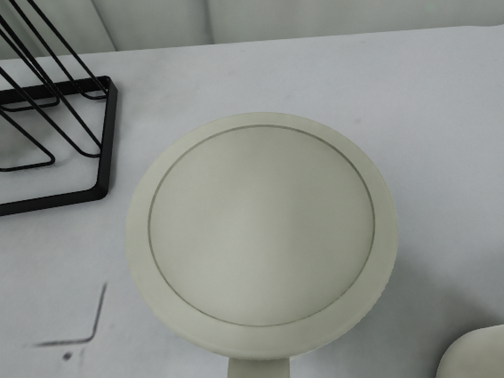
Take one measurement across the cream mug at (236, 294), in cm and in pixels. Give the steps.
Real size ~ 6.1 cm
Endpoints: (124, 243), (335, 339)
Apparent size = sqrt((335 - 124)**2 + (339 - 243)**2) = 232 px
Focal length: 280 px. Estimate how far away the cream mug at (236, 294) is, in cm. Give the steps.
Distance from the camera = focal length * real size / apparent size = 280 * 6.1 / 232 = 7.4 cm
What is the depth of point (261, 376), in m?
0.07
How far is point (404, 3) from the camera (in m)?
0.29
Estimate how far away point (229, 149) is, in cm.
9.5
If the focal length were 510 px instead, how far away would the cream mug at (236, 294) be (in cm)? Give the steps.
Distance from the camera = focal length * real size / apparent size = 510 * 6.1 / 232 = 13.4 cm
